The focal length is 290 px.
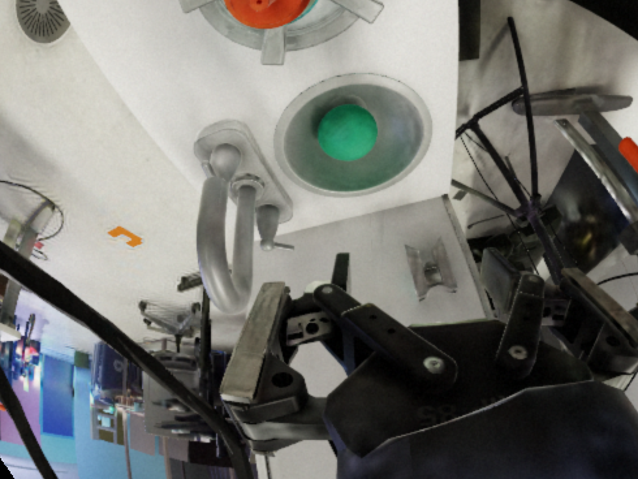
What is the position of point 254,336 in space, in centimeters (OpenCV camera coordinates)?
(-2.1, 3.0, 8.7)

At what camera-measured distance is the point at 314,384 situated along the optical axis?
30.2 cm

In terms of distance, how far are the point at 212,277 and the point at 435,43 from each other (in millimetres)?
246

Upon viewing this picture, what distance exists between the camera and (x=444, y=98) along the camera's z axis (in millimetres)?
239

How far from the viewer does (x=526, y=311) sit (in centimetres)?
7.9

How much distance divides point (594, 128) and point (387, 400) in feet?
3.643

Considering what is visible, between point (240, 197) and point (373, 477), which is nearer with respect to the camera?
point (373, 477)

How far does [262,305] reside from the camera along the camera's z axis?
0.337 feet

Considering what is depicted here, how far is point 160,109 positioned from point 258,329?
0.784ft

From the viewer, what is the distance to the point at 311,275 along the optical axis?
37.3 cm

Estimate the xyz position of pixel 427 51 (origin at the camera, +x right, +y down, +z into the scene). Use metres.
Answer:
(0.087, -0.159, 0.198)

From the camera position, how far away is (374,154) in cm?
34.8

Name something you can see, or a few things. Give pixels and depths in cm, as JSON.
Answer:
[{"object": "grey faucet", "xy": [225, 298], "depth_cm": 18.1}, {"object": "faucet handle", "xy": [227, 167], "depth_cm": 24.5}]

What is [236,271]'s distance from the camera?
0.242 meters

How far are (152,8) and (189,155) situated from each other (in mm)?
156

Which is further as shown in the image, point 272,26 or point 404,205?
point 404,205

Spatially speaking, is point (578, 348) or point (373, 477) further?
point (578, 348)

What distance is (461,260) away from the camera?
0.319m
